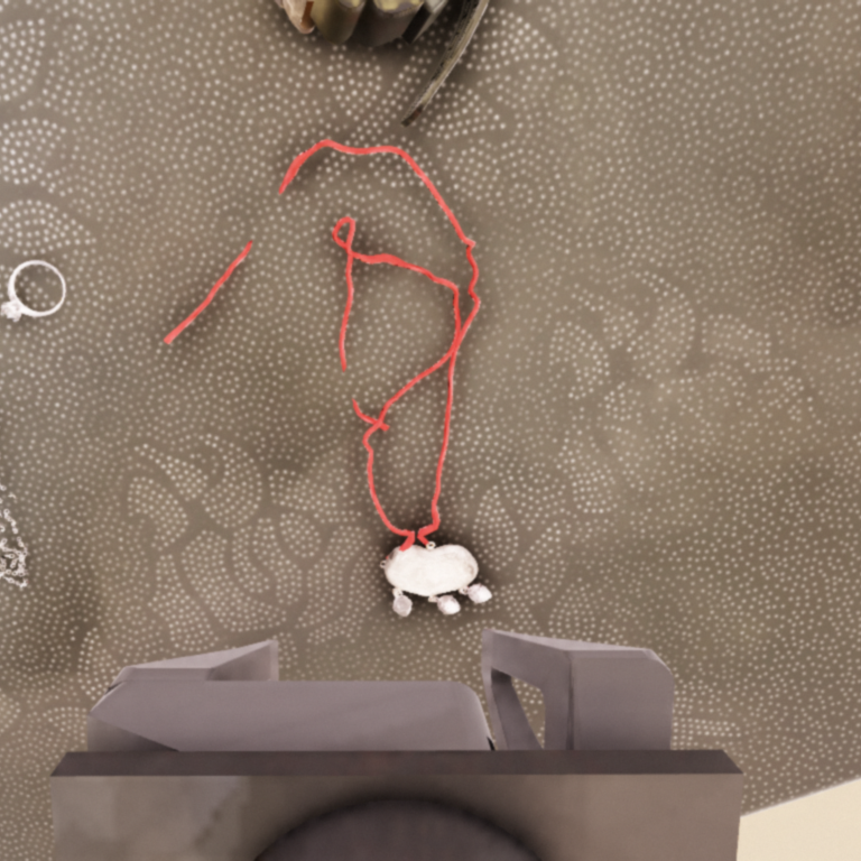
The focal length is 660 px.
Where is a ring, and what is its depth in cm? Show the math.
Location: (14, 307)
Edge pixels: (7, 293), (64, 283)
Size in pixels = sqrt((64 - 7)**2 + (293 - 283)**2) = 58 px
True size ~ 2.0 cm
Distance = focal length * true size / size in pixels = 660 * 2.0 / 58 = 22.8 cm
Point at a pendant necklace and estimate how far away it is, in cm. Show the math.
Location: (416, 568)
Edge pixels: (395, 548), (488, 599)
Size in pixels = sqrt((488 - 395)**2 + (599 - 548)**2) = 106 px
True size ~ 4.2 cm
Distance = focal length * true size / size in pixels = 660 * 4.2 / 106 = 26.2 cm
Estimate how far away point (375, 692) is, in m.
0.121
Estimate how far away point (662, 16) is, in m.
0.213
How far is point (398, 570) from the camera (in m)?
0.248
